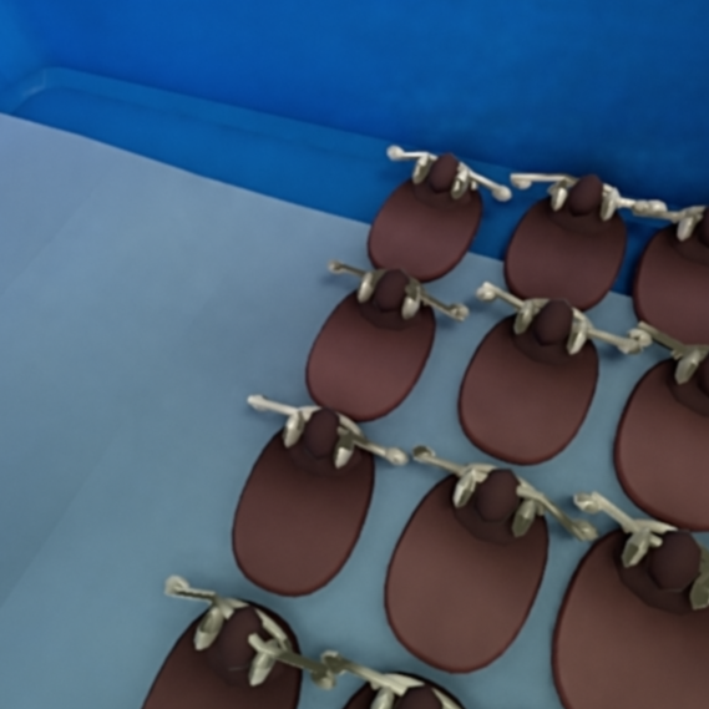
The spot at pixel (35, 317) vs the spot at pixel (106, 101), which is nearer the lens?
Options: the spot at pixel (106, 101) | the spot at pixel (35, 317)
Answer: the spot at pixel (35, 317)
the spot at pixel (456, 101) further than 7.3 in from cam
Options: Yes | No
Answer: No
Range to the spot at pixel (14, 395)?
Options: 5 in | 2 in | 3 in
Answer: 5 in
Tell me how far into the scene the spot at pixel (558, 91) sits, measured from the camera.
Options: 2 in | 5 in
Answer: 5 in
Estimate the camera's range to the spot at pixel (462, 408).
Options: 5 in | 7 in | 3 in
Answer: 5 in
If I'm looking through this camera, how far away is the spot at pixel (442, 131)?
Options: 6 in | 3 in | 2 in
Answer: 6 in
